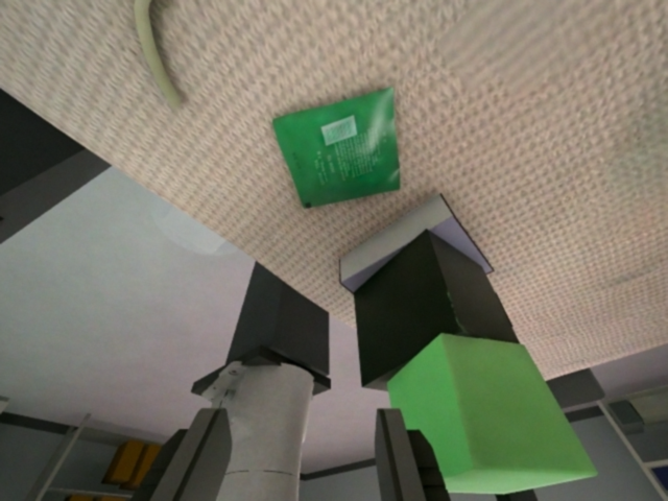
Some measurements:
In terms of distance to the camera, between the shallow rectangular box located at x=361, y=261 and the green packet located at x=320, y=141 the larger belongs to the shallow rectangular box.
The camera is separated from the black box located at x=458, y=286 by 206 millimetres.
The distance from the point at x=457, y=434 to the black box located at x=458, y=286 is 99 millimetres.
As the crow flies, the point at x=157, y=474 to the green cube located at x=488, y=407 is 151 millimetres.
